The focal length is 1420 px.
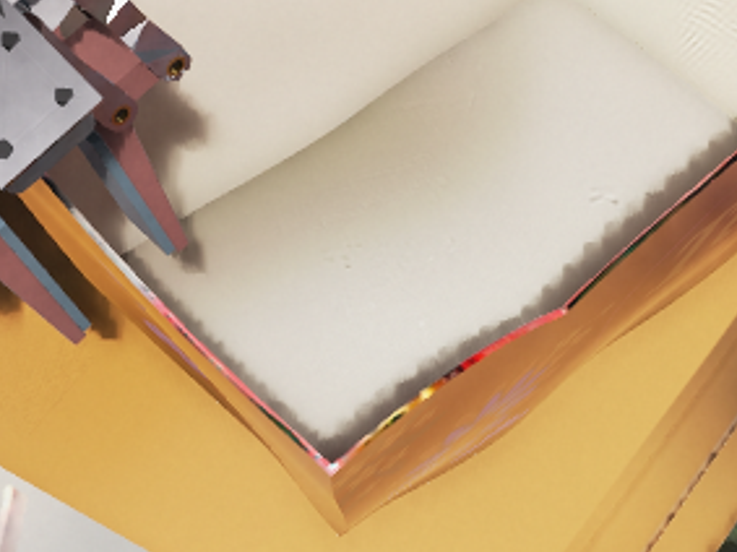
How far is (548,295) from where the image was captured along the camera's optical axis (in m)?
0.576

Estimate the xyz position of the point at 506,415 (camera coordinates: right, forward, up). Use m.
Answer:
(0.047, 0.485, -0.047)

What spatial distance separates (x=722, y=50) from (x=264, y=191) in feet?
0.711

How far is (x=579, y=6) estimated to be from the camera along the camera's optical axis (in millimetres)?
682

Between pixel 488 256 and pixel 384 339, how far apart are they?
0.062 m

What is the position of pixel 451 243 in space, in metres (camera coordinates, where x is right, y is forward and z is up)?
(0.034, 0.588, 0.013)

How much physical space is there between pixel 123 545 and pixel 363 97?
234mm

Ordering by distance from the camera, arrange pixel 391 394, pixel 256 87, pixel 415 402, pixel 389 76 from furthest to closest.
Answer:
1. pixel 389 76
2. pixel 256 87
3. pixel 391 394
4. pixel 415 402

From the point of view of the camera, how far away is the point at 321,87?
0.606m

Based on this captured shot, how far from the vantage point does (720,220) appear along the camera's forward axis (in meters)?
0.473

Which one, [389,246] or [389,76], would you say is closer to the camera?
[389,246]

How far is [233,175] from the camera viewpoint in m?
0.590

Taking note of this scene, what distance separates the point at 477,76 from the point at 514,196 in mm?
71

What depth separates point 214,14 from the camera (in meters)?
0.542

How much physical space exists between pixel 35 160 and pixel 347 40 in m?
0.342

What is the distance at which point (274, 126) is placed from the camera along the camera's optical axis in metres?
0.595

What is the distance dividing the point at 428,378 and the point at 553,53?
7.59 inches

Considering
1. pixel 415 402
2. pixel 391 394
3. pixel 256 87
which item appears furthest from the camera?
pixel 256 87

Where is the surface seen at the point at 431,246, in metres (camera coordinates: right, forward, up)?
(0.026, 0.586, 0.012)

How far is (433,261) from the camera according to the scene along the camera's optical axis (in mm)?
581

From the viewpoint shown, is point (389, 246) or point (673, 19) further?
point (673, 19)

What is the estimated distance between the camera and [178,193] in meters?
0.573

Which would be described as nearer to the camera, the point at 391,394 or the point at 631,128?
the point at 391,394
